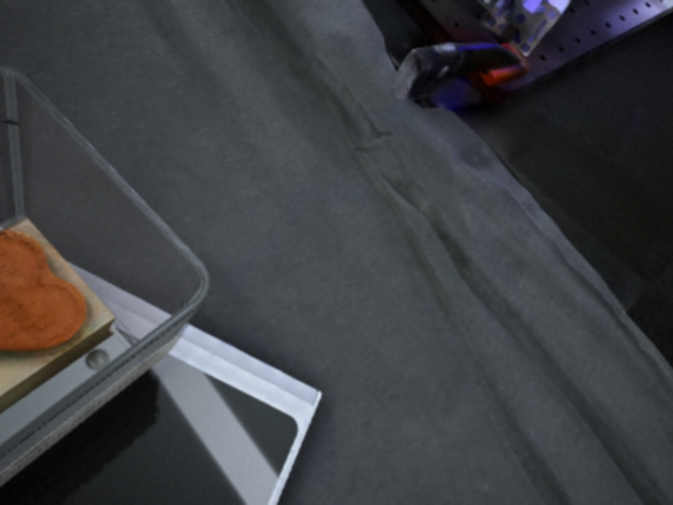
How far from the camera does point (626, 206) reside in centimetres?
41.4

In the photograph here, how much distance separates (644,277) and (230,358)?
0.909 ft

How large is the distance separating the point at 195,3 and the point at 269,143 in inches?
4.08

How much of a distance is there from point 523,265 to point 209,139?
0.606 feet

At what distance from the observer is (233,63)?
351 millimetres

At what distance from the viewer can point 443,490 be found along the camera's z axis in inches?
10.87

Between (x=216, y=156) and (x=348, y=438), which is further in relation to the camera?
(x=216, y=156)

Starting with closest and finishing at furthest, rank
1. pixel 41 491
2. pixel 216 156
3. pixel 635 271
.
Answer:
1. pixel 41 491
2. pixel 216 156
3. pixel 635 271

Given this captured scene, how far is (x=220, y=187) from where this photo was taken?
0.311 metres

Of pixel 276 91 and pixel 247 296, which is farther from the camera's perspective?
pixel 276 91

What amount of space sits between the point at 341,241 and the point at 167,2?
17.1 cm

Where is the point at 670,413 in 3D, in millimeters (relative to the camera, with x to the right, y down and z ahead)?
(190, 91, 341)

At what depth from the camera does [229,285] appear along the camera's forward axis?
286mm

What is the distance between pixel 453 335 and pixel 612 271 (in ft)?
0.441

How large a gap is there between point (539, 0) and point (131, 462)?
0.384 meters

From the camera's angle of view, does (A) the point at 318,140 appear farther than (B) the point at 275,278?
Yes

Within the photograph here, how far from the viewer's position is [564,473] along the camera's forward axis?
0.296 m

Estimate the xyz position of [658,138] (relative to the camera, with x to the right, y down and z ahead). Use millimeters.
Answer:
(250, -89, 467)

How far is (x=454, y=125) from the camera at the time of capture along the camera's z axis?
0.378 meters

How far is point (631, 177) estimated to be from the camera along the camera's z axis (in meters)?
0.432

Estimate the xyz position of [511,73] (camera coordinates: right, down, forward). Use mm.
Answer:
(117, -120, 404)

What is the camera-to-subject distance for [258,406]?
0.809 ft

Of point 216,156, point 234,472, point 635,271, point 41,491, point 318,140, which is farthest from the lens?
point 635,271
